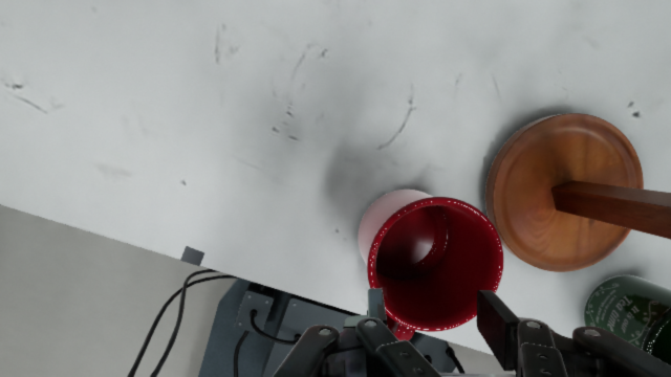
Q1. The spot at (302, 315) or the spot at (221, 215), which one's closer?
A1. spot at (221, 215)

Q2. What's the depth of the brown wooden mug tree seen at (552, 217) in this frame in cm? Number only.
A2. 33.5

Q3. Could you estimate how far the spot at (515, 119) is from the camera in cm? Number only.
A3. 33.8

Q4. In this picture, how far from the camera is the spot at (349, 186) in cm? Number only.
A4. 33.4

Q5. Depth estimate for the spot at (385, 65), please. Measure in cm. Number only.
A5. 32.2

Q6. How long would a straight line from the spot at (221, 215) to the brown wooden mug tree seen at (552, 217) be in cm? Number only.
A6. 30.6

